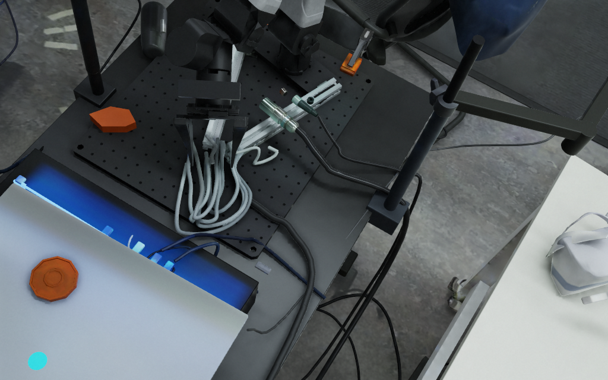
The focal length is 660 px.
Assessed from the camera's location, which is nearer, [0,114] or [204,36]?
[204,36]

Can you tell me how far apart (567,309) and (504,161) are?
1.11 metres

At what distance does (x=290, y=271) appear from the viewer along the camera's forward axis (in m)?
1.10

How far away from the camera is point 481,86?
7.652 feet

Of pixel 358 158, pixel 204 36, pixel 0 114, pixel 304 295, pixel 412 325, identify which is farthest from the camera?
pixel 0 114

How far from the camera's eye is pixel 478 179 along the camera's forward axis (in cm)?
214.3

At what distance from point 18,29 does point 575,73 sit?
1963mm

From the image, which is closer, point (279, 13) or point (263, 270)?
point (263, 270)

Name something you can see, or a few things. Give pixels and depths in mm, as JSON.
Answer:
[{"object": "coiled grey cable", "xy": [197, 215], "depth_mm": 1102}, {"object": "orange round cap", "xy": [51, 282], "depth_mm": 893}, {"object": "black cable", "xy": [303, 136], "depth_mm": 1142}]

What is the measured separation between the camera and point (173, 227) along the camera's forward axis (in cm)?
111.4

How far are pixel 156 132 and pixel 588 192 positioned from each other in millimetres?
827

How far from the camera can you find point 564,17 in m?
2.56

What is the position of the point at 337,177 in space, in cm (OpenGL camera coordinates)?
(6.1, 2.3, -120.5)

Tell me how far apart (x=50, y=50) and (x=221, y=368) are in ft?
5.00

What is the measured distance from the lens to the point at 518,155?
221.0 cm

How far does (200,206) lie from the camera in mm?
1098

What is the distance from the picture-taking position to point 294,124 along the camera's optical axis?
44.86 inches

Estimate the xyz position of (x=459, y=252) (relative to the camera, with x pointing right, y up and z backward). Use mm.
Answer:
(475, -191, -2005)
